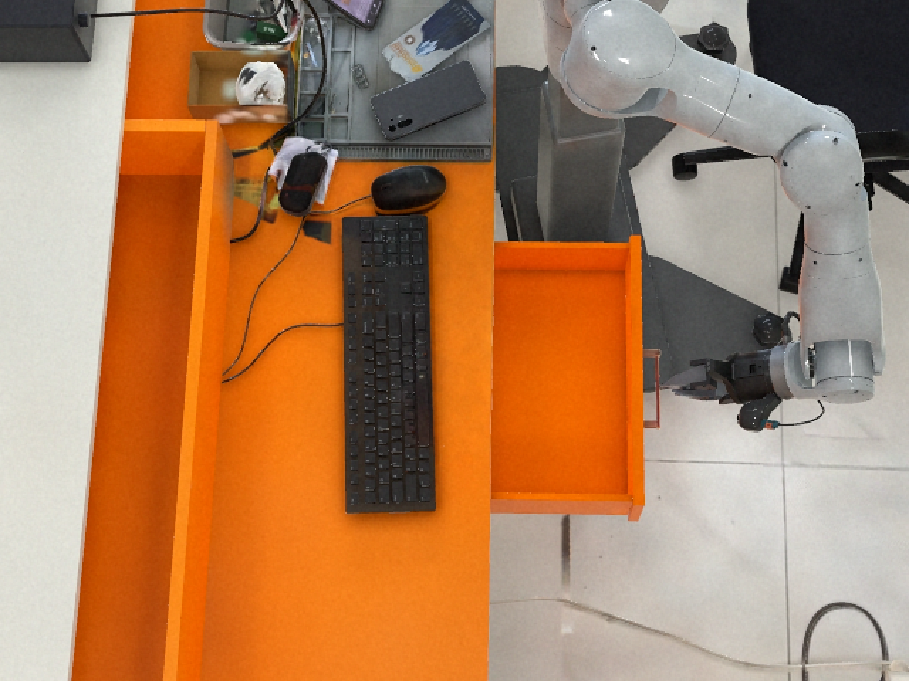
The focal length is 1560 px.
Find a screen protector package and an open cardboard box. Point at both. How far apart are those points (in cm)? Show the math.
Screen protector package: at (441, 31), depth ≈ 241.3 cm
Open cardboard box: at (236, 95), depth ≈ 236.9 cm
Gap in the image plane ≈ 32.7 cm
Depth gap = 241.3 - 236.9 = 4.4 cm
Distance = sqrt(gap in the image plane^2 + depth gap^2) = sqrt(32.7^2 + 4.4^2) = 33.0 cm
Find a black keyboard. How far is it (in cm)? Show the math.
Location: (378, 322)
Edge pixels: (386, 215), (390, 511)
Size in the image = sqrt((390 - 386)^2 + (511 - 215)^2) = 296 px
Physical size ≈ 44.1 cm
Depth = focal length * physical size / size in the image = 1560 * 44.1 / 296 = 232.4 cm
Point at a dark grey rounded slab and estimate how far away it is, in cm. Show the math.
Location: (459, 87)
Edge pixels: (377, 119), (478, 79)
Size in the image = sqrt((478 - 377)^2 + (119 - 79)^2) = 109 px
Physical size ≈ 16.5 cm
Depth = focal length * physical size / size in the image = 1560 * 16.5 / 109 = 236.1 cm
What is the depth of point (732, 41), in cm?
316.5
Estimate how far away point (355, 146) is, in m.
2.363
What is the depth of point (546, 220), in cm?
284.2
